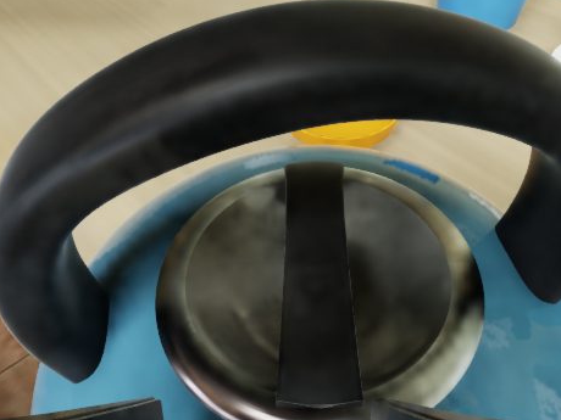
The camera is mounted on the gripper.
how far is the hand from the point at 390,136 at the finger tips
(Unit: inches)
My estimate: 11.0 in.
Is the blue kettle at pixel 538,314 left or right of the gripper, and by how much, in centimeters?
7.6 cm right, roughly.
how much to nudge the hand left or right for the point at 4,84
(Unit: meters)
0.232 m left or so.
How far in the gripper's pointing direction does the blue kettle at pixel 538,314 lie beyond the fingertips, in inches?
Still 1.7 in.
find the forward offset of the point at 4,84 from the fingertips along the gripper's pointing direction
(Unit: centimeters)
Something like 34.7 cm.
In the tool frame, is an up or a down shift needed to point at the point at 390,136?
Move the gripper down.
